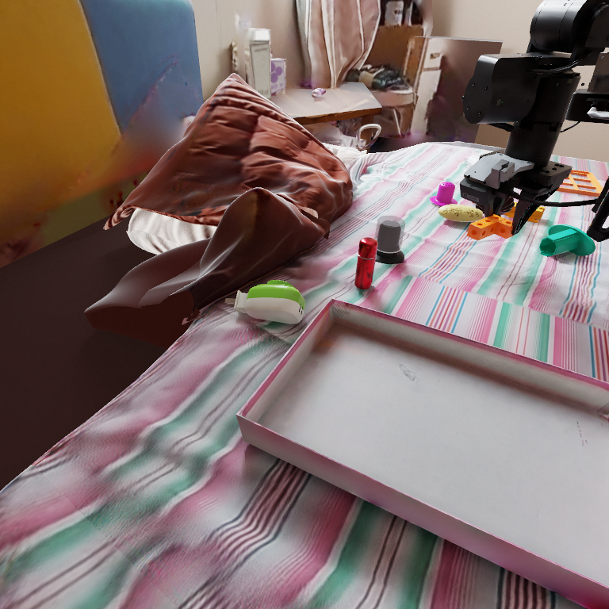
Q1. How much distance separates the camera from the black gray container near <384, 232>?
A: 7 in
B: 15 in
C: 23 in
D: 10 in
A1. C

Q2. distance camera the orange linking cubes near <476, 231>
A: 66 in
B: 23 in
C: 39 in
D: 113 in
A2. B

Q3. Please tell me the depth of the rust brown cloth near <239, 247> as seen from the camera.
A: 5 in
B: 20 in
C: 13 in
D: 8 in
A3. B

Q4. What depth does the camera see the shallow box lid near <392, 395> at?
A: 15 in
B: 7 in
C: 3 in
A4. A

